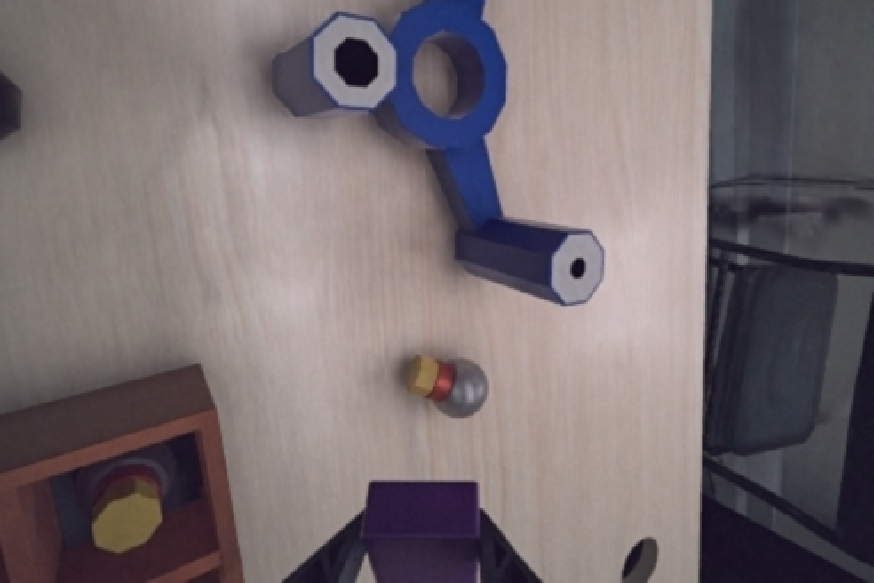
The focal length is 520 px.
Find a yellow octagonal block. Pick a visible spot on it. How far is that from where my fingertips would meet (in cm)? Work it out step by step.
Where the fingertips would meet: pixel (423, 516), depth ≈ 11.6 cm
Yellow octagonal block: pixel (137, 512), depth ≈ 18.7 cm
Ahead = object depth − fingertip depth = 18.7 − 11.6 = 7.1 cm
Right of the fingertips ≈ -10.9 cm
Down from the fingertips ≈ 3.8 cm
Total distance = √(ahead² + right² + down²) = √(7.1² + (-10.9)² + 3.8²) = 13.6 cm
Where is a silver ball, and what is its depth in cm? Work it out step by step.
Pixel: (460, 375)
Edges: (448, 415), (467, 359)
Size in the image = √((467 − 448)² + (415 − 359)²) = 59 px
Physical size ≈ 3.2 cm
Distance = focal length × physical size ÷ size in the image = 520 × 3.2 ÷ 59 = 28.2 cm
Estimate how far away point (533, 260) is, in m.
0.248
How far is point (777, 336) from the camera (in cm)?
100.9
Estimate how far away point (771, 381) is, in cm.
101.4
